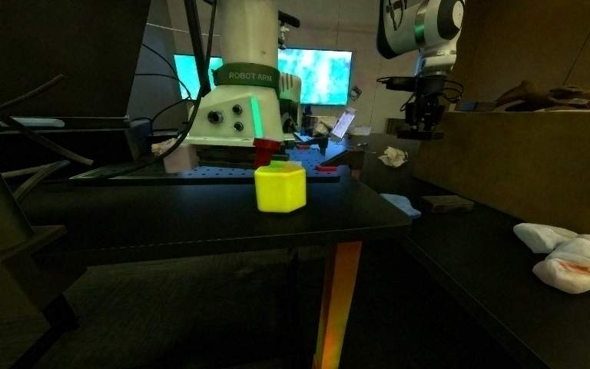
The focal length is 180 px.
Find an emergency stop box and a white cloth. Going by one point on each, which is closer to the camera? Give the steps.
Emergency stop box: pixel (278, 178), depth ≈ 21.6 cm
White cloth: pixel (398, 160), depth ≈ 92.3 cm
Comparison: 21.6 < 92.3
Closer to the camera: emergency stop box
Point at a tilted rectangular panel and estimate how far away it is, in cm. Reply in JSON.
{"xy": [348, 120], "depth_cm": 143.9}
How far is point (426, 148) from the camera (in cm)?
71.0
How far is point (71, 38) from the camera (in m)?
0.301
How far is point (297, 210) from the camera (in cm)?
24.4
